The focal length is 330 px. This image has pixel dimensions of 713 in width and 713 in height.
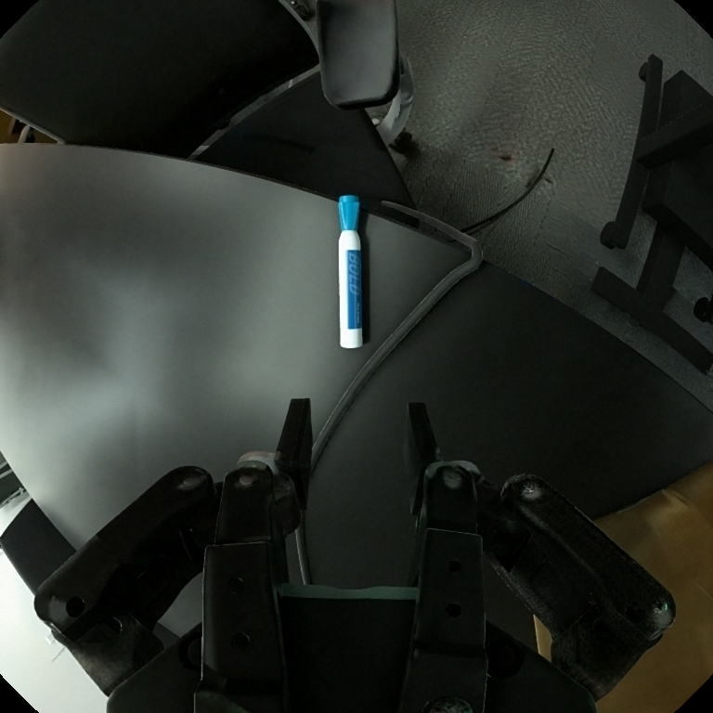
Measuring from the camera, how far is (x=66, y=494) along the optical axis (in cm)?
58.0

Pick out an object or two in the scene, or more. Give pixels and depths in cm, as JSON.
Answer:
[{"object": "marker", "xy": [351, 305], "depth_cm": 25.8}]

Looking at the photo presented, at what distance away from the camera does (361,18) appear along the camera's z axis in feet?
0.80

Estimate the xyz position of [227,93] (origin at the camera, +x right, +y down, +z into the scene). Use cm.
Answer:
(-25.1, -51.3, 46.2)

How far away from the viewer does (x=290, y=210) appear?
26.7cm

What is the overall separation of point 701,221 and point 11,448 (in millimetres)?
2334

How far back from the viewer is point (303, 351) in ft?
0.98

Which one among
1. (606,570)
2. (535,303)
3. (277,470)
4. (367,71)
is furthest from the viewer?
(367,71)

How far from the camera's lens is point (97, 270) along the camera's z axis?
34.5cm

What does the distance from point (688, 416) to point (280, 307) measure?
1.441 feet

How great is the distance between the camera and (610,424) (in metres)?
0.24

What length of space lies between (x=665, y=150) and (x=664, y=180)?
0.278ft

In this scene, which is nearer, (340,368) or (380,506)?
(340,368)

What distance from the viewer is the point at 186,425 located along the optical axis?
362mm

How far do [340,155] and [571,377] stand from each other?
0.51 meters

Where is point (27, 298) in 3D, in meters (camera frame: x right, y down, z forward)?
(-0.672, -0.118, 0.423)

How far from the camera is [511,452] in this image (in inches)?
10.82

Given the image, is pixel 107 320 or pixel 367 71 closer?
pixel 367 71
